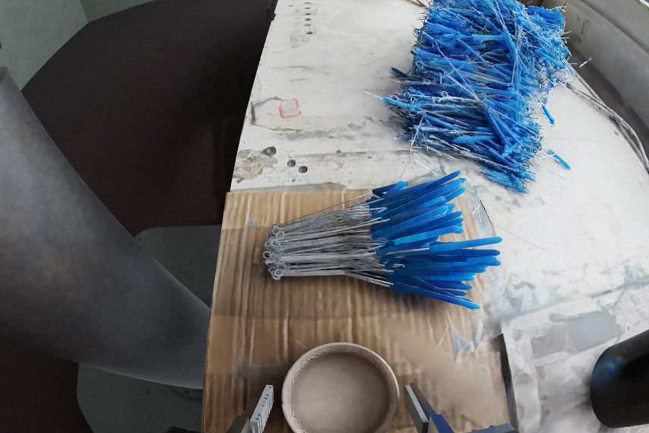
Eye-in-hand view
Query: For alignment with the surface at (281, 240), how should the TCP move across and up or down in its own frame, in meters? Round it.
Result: Left: 0.04 meters, then up: 0.09 meters.
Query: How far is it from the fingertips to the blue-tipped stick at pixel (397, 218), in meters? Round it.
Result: Around 0.12 meters.
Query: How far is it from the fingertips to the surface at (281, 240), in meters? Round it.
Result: Around 0.11 meters.
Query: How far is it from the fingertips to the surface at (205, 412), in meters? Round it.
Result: Around 0.09 meters.
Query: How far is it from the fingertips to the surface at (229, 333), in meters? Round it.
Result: Around 0.09 meters.
